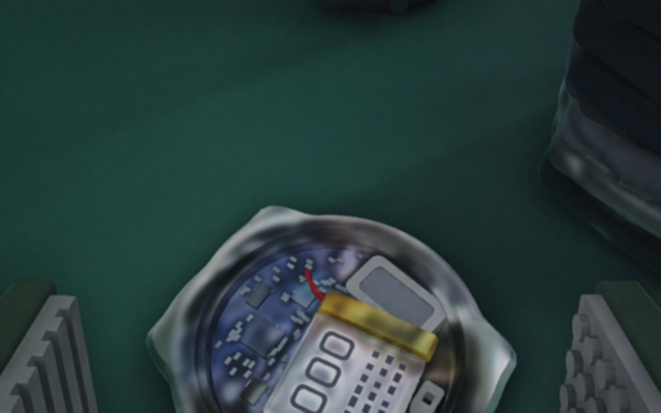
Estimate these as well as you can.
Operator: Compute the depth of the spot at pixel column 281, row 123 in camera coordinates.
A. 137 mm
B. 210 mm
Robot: A
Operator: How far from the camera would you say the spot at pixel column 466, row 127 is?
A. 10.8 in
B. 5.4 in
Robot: B
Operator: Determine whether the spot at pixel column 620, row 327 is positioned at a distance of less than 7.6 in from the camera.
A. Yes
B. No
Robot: A
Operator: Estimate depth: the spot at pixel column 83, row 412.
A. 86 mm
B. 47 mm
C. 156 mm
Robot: A
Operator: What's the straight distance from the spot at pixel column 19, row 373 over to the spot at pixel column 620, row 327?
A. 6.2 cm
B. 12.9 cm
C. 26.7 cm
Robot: A
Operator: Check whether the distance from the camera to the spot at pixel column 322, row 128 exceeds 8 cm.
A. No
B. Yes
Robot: B
